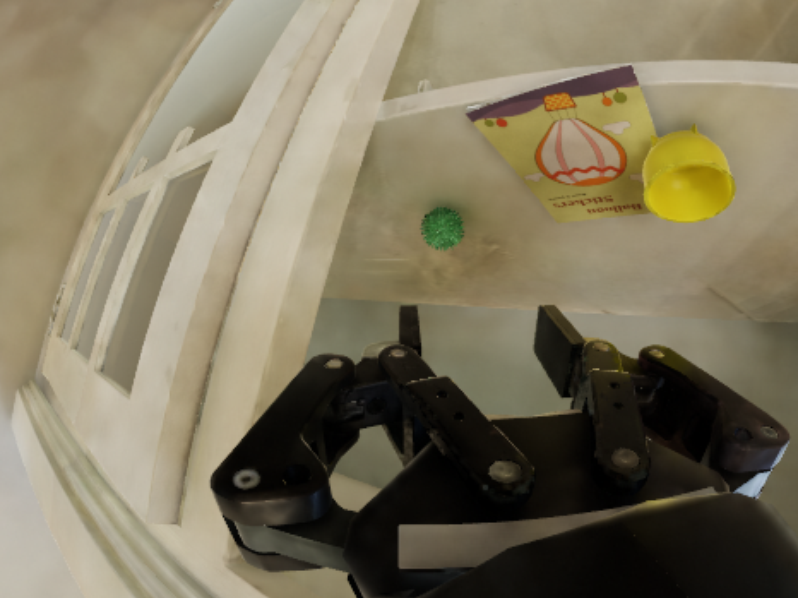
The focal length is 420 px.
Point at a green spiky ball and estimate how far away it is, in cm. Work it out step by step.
Pixel: (437, 223)
Edges: (421, 224), (463, 233)
Apparent size = √((463 - 421)² + (233 - 224)²) = 43 px
Actual size ≈ 3.6 cm
Depth = focal length × actual size / apparent size = 420 × 3.6 / 43 = 35.2 cm
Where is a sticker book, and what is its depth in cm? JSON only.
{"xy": [562, 124], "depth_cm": 22.1}
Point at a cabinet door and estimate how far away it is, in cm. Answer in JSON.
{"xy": [182, 177], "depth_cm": 32.0}
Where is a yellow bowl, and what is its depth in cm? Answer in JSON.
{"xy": [675, 180], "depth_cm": 22.2}
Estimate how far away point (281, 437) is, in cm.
8.4
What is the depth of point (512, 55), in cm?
48.9
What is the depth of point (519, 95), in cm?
20.8
